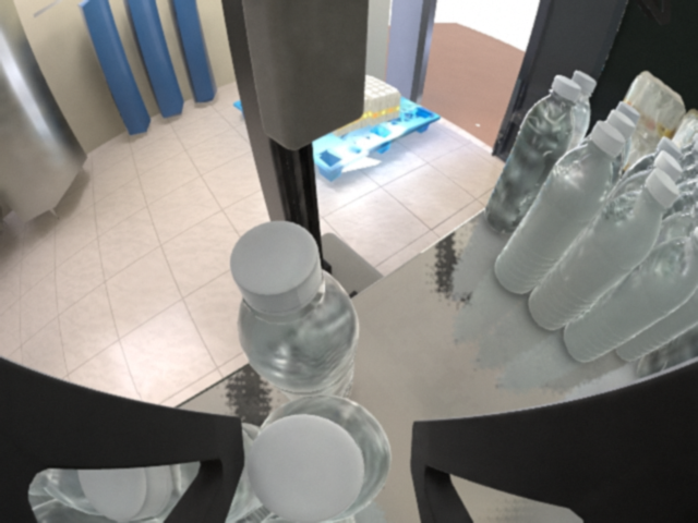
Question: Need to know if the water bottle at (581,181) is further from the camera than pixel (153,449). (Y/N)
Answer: Y

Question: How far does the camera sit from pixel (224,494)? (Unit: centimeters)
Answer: 5.0 centimeters

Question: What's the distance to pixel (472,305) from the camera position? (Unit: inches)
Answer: 12.4 inches

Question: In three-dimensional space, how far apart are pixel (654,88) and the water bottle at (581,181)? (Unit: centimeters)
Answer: 113.5 centimeters

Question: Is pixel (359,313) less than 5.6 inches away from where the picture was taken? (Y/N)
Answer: N

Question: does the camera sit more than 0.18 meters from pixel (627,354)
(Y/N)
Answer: Y

